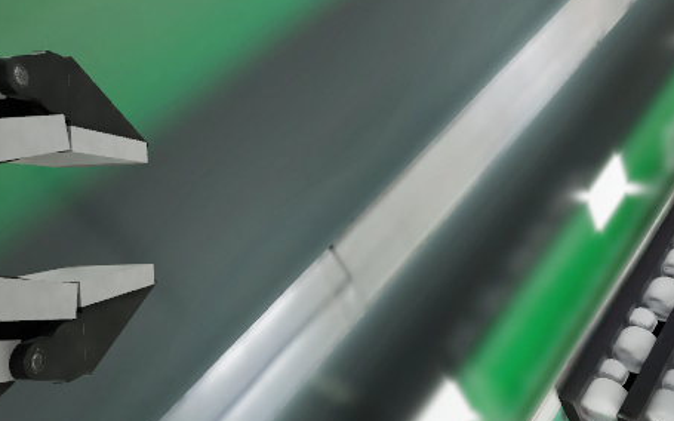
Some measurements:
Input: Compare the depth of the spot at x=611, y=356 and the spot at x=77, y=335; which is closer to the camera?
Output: spot at x=77, y=335
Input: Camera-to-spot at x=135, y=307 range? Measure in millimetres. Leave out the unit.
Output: 150
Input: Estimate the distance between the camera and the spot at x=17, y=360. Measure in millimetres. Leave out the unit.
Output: 107
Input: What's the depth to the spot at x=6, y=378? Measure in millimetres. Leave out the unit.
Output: 107
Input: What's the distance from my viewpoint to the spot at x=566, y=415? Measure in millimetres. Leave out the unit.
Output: 753
